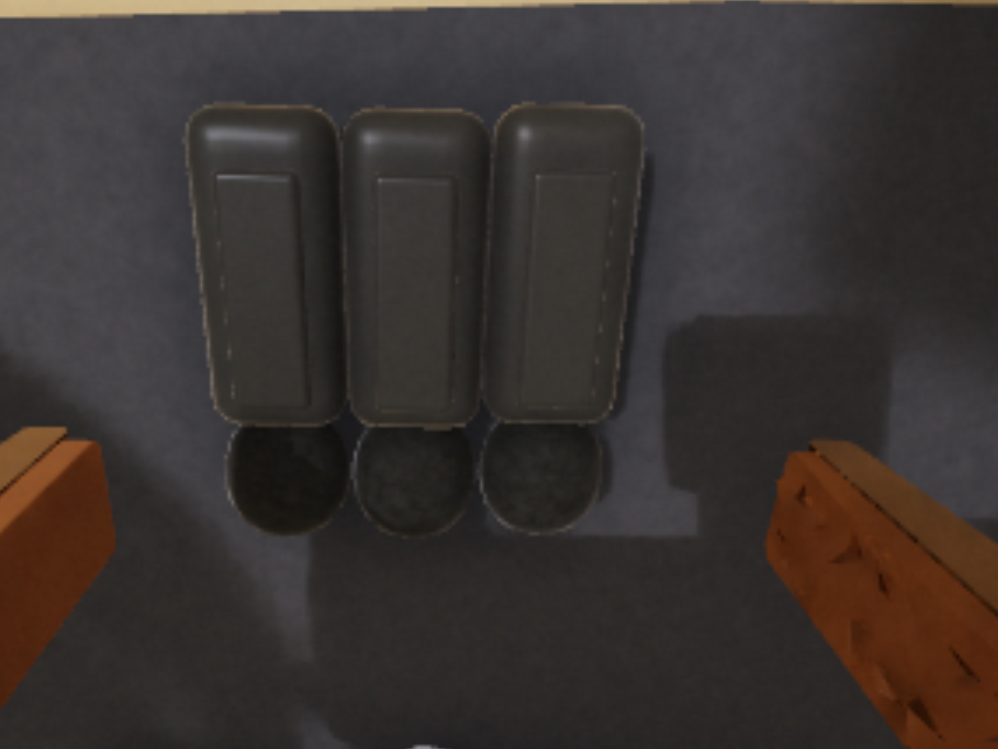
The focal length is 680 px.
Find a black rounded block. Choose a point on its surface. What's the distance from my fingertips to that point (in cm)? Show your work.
Where the fingertips would meet: at (441, 500), depth ≈ 6.6 cm
Black rounded block: at (288, 341), depth ≈ 8.4 cm
Forward = object depth - fingertip depth = 8.4 - 6.6 = 1.8 cm
Right of the fingertips ≈ -1.9 cm
Down from the fingertips ≈ -1.6 cm
Total distance = √(forward² + right² + down²) = √(1.8² + (-1.9)² + (-1.6)²) = 3.1 cm
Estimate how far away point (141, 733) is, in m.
0.126
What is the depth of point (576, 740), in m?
0.128
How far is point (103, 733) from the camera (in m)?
0.126
